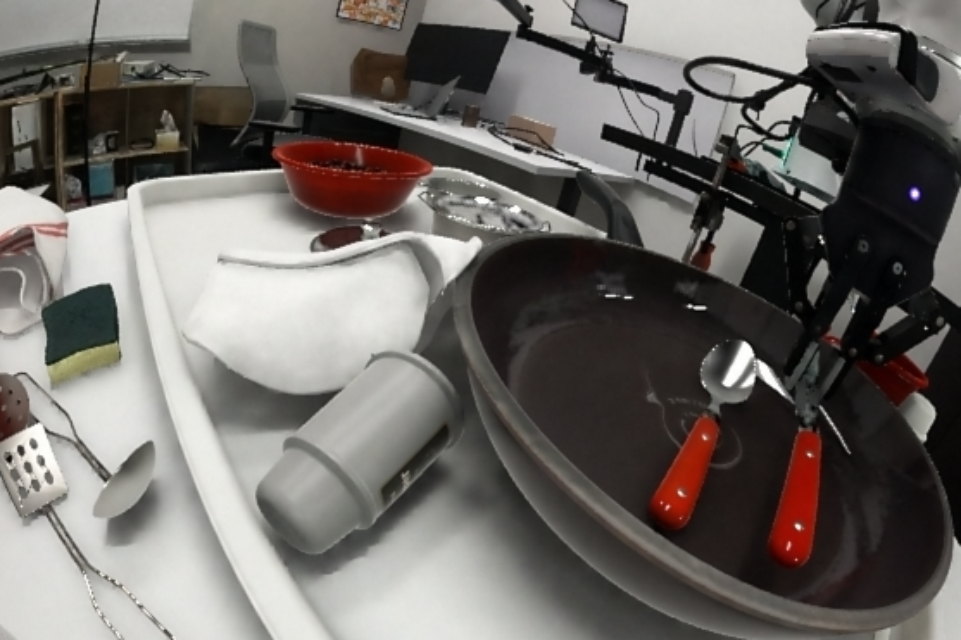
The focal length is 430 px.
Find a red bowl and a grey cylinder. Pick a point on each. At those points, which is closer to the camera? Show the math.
Red bowl: at (304, 185), depth ≈ 34.8 cm
Grey cylinder: at (311, 482), depth ≈ 10.8 cm
Comparison: 10.8 < 34.8
Answer: grey cylinder
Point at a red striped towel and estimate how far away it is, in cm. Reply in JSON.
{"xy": [21, 256], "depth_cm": 16.8}
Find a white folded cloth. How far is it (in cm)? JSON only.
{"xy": [361, 283], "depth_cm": 19.1}
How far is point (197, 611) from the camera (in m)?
0.09
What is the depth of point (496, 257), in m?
0.23
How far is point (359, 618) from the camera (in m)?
0.10
